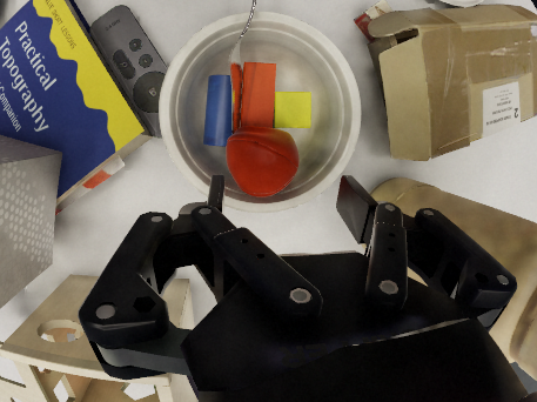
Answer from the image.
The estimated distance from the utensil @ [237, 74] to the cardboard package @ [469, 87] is 22 centimetres.
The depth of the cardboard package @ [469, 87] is 22 centimetres.
